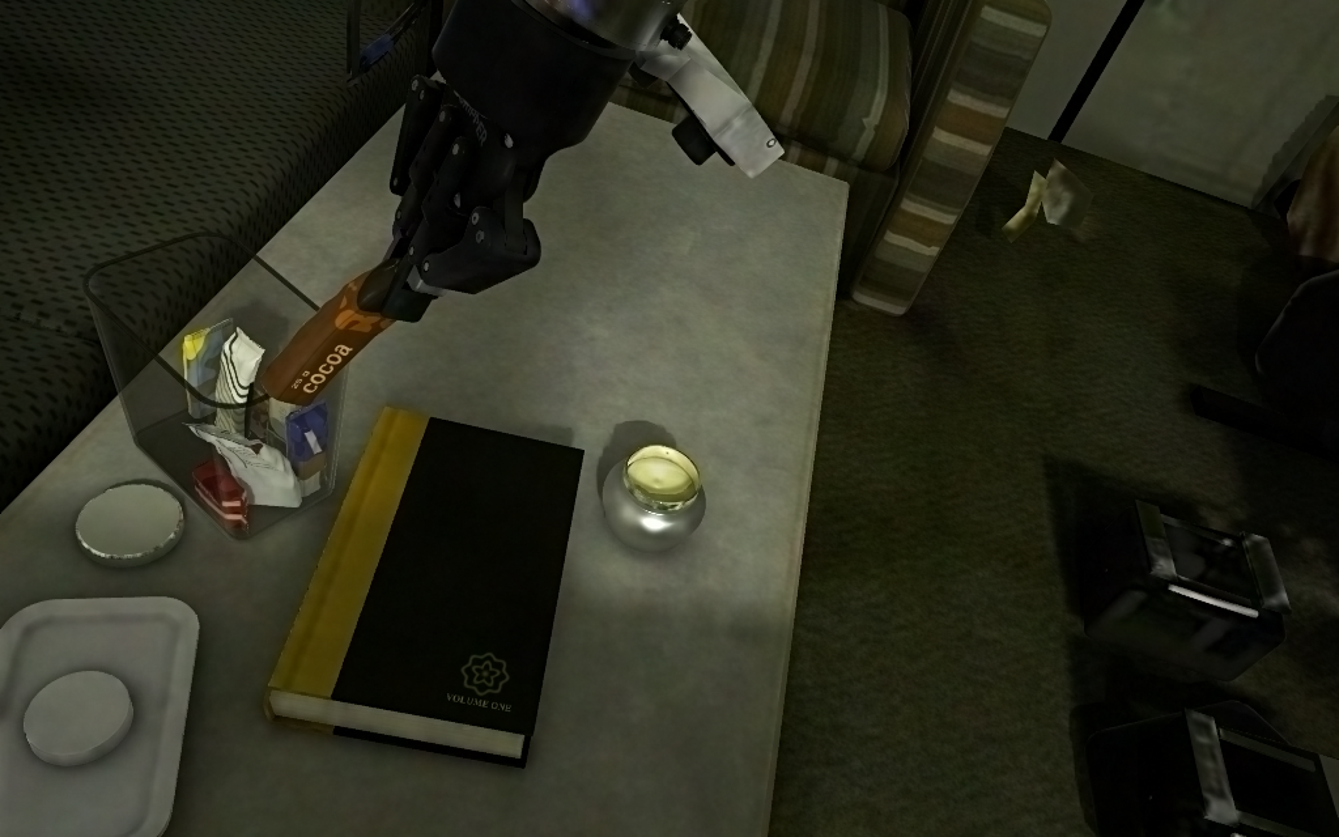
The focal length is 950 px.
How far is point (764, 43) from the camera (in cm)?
153.9
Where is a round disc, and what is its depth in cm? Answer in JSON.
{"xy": [152, 523], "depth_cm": 65.4}
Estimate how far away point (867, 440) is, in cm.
160.9
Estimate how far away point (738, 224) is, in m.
1.137
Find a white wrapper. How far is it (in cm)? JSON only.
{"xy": [236, 373], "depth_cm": 68.8}
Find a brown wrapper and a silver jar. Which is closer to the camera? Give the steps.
Brown wrapper: at (360, 313), depth ≈ 47.2 cm
Silver jar: at (642, 491), depth ≈ 73.8 cm
Compare the depths: 47.2 < 73.8
Closer: brown wrapper
